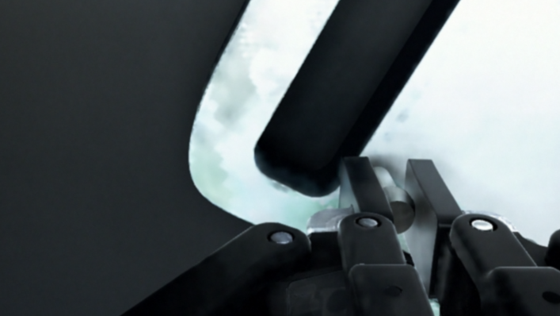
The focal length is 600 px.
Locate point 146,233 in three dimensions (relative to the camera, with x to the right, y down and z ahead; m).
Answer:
(-0.047, 0.027, 0.212)

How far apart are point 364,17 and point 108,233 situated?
0.11m

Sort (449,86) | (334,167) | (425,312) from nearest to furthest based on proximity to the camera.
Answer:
(425,312) < (449,86) < (334,167)

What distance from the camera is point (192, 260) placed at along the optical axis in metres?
0.22

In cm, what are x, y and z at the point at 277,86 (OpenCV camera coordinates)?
(-0.1, -2.0, 16.5)

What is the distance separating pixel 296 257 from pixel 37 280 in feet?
0.46

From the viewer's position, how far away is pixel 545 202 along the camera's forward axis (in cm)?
18.3

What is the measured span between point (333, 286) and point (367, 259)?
0.01 m

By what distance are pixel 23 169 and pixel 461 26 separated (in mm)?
145

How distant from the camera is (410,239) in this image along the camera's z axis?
16.1cm

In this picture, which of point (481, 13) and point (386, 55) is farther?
point (386, 55)

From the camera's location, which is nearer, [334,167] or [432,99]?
[432,99]

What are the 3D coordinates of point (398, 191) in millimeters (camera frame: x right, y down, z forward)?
(31, 9, 155)

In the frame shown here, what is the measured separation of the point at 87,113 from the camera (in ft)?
0.64

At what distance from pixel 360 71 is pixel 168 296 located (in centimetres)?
11.3

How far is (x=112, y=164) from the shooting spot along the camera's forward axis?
20.2 cm

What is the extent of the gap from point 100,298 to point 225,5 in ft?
0.38

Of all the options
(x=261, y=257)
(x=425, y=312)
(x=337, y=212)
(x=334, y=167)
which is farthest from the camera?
(x=334, y=167)

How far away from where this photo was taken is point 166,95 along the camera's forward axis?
0.19 meters

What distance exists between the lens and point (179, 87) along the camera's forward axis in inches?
7.57

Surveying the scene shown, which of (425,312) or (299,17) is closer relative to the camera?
(425,312)

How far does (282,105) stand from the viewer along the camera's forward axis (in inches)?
7.69

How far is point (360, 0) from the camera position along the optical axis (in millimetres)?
183
